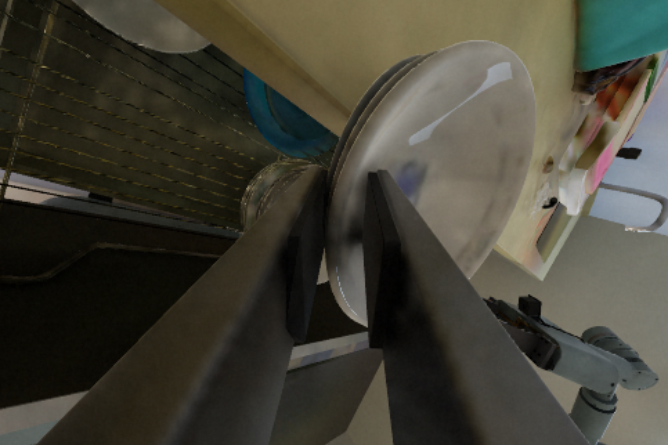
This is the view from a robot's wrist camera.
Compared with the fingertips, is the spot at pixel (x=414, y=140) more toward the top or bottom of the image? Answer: Top.
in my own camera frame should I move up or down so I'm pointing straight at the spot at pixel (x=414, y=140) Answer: Up.
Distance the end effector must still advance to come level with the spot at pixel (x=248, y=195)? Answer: 29.7 cm.
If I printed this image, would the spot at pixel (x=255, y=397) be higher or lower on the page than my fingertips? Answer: Lower.
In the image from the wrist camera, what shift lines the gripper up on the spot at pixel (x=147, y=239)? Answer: 32.5 cm to the left / 15.4 cm down.
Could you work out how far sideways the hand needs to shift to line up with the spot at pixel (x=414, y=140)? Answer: 2.7 cm to the right.
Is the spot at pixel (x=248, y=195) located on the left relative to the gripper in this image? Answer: Yes.
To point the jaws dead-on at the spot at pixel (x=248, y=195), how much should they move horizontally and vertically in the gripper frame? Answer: 17.6 cm to the left / 10.0 cm down.
